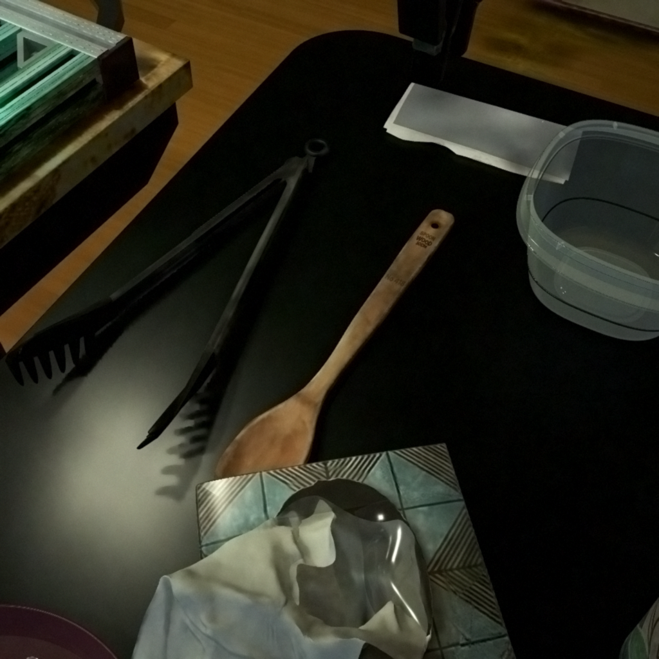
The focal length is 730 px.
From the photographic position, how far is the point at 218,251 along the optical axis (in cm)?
56.6

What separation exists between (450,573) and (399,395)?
0.211 meters

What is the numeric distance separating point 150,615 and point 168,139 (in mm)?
518

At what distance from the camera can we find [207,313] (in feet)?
1.734

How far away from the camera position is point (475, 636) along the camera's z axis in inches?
10.82

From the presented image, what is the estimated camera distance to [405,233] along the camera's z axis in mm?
586

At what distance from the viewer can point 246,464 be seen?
17.61 inches

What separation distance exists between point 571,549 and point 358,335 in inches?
7.62

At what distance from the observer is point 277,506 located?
302 millimetres

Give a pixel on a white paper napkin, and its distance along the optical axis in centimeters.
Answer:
(506, 128), 66.8 centimeters

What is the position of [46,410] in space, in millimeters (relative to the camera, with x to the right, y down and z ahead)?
(-185, 53, 474)

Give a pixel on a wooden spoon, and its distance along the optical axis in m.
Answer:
[254,451], 0.453 m

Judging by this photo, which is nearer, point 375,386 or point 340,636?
point 340,636

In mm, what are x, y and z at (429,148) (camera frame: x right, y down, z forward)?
(90, -163, 653)

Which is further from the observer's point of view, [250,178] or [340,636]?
[250,178]

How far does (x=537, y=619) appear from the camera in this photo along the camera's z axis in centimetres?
40.8

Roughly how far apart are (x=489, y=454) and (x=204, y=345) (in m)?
0.208

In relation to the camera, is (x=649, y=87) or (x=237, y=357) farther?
(x=649, y=87)

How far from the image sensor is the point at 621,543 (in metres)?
0.437
